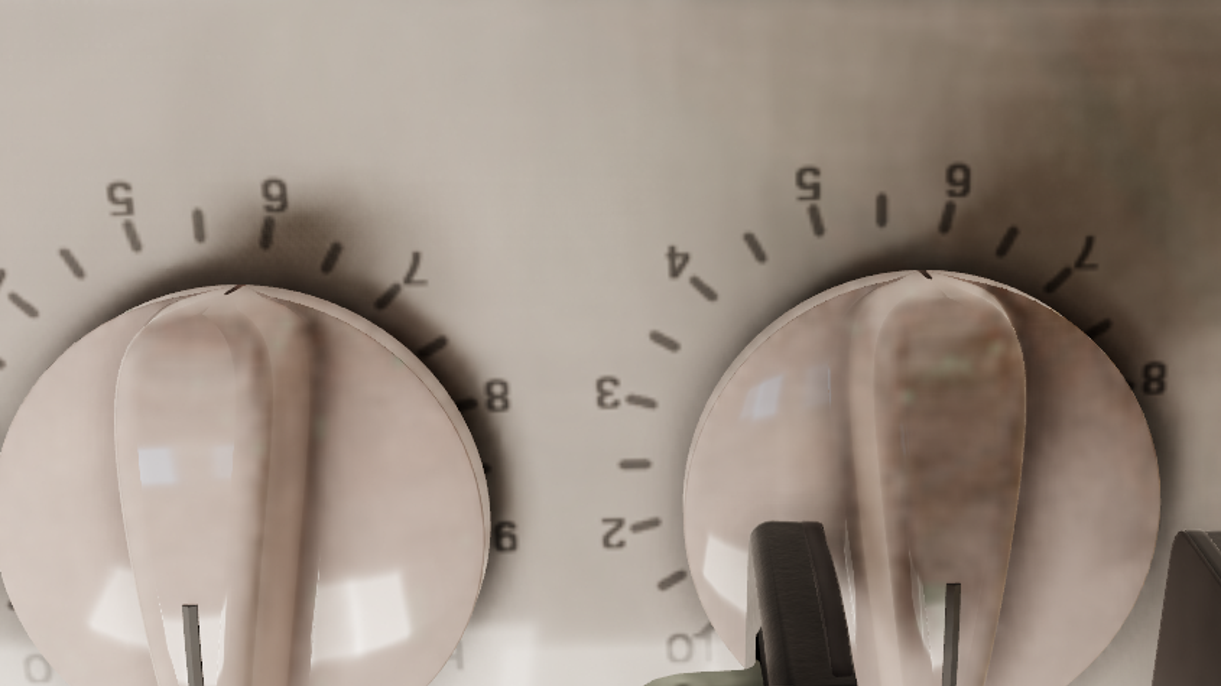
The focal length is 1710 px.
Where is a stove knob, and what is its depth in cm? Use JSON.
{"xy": [948, 464], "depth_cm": 16.3}
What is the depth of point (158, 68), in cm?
17.5
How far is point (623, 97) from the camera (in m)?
0.178
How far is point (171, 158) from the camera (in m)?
0.178
